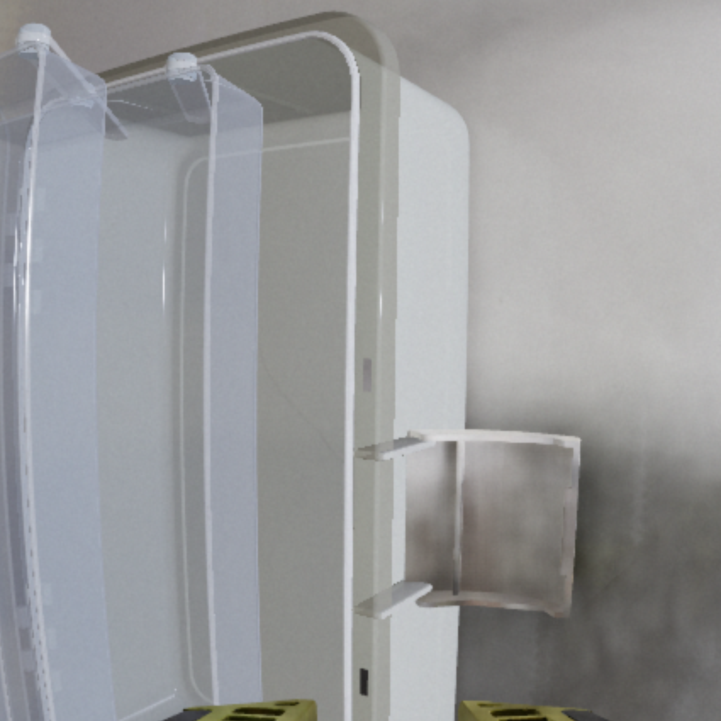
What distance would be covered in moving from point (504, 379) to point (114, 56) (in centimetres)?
24.3

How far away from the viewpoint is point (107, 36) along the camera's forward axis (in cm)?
35.2

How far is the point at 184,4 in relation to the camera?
0.323 metres

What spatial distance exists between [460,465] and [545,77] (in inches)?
4.88

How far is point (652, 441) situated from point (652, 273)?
5.0 cm

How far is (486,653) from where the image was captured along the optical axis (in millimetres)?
257

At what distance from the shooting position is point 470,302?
0.836ft

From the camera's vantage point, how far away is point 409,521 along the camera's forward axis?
0.217m

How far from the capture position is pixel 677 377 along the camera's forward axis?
0.219 meters

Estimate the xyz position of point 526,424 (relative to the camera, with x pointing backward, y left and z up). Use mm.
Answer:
(-246, -52, -20)

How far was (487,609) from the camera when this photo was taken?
0.840 feet

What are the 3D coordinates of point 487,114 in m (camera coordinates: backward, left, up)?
(-0.248, -0.041, 0.080)

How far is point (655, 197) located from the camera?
0.721 ft

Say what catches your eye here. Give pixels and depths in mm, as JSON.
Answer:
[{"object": "clear plastic box", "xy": [163, 416], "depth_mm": 224}]
